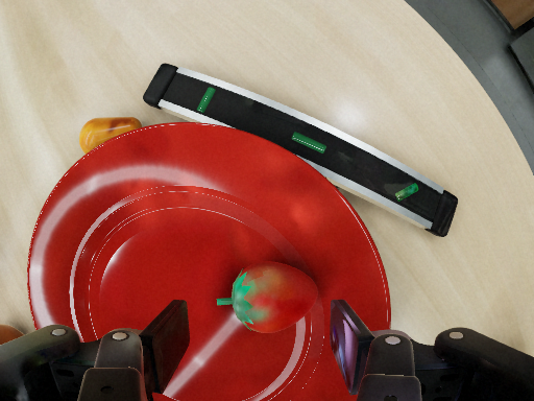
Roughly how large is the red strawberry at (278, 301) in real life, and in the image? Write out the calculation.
Real size ≈ 4.1 cm
Endpoints: (240, 272), (300, 319)
Size in the image = √((300 − 240)² + (319 − 272)²) = 76 px
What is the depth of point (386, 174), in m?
0.161
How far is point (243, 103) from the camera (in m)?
0.161
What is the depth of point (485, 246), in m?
0.172
